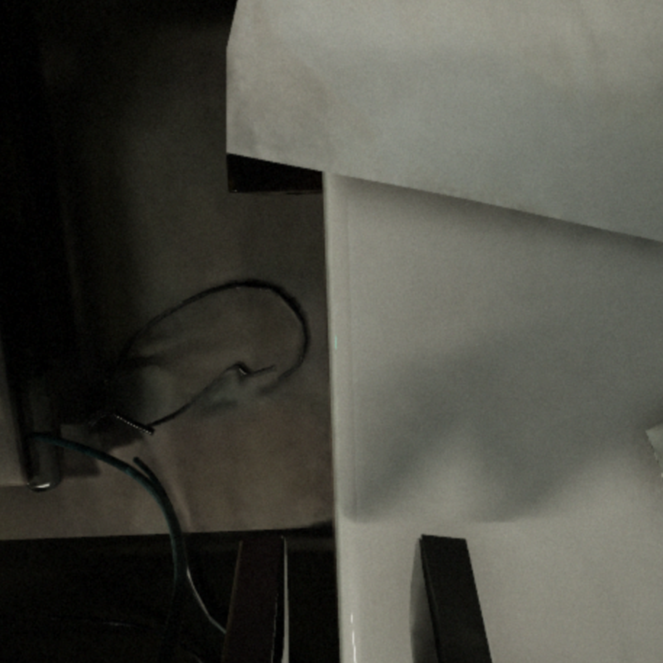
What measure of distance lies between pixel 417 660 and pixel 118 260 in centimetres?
93.3

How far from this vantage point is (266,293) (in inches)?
39.87

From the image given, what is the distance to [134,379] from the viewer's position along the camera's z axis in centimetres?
102.2

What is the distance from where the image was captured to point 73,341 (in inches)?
39.96

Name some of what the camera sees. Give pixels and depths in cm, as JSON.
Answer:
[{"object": "dark teal cable", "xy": [151, 488], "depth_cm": 73.4}]

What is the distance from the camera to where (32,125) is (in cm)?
98.3

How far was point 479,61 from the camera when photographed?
133mm

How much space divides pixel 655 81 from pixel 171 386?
925 millimetres

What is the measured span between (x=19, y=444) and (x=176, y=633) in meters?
0.51

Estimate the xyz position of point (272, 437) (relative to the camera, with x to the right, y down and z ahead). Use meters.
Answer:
(-0.071, 0.129, 1.035)

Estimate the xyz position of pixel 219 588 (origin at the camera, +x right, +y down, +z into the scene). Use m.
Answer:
(-0.137, 0.315, 1.043)

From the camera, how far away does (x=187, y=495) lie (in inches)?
41.03

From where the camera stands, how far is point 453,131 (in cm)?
13.4

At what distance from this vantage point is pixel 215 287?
1005mm
